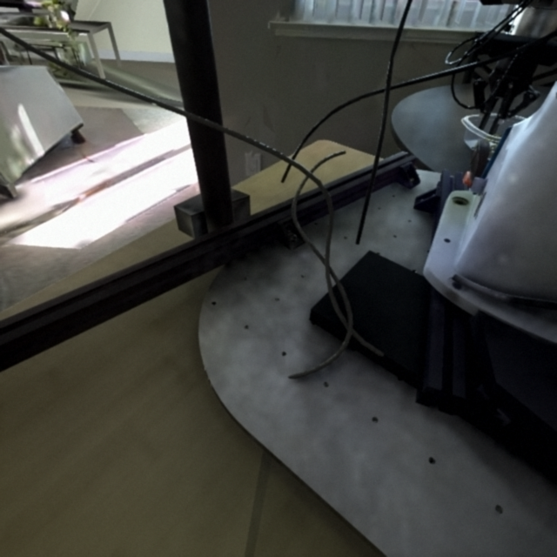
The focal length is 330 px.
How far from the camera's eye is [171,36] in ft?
0.745

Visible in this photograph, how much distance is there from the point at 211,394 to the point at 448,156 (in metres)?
0.772

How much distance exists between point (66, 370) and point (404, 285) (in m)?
0.290

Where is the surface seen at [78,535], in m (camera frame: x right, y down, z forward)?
(-0.113, 0.145, 0.187)

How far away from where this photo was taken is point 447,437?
0.220 meters

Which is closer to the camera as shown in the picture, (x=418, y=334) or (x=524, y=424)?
(x=524, y=424)

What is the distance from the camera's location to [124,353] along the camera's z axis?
269 mm

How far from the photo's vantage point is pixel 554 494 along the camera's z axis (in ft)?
0.650

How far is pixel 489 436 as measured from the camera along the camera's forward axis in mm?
221

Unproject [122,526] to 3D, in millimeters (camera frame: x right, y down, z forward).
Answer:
(-90, 143, 190)

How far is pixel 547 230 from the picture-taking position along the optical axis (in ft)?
0.725

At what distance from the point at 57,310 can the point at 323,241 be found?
0.255 metres

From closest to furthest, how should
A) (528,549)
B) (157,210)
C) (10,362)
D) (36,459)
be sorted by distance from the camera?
1. (528,549)
2. (36,459)
3. (10,362)
4. (157,210)

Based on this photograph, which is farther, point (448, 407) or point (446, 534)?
point (448, 407)

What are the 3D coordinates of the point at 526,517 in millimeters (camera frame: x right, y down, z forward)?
(143, 137, 190)

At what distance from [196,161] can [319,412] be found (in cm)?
22.9

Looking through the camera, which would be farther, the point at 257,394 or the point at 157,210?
the point at 157,210

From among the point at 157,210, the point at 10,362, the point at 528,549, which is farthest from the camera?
the point at 157,210

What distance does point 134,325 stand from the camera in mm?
289

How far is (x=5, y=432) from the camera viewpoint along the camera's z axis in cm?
22.4

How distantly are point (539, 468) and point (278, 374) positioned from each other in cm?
17.6

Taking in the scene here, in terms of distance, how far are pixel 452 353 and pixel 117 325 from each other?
27.1 cm

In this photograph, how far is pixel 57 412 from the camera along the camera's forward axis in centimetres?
23.4
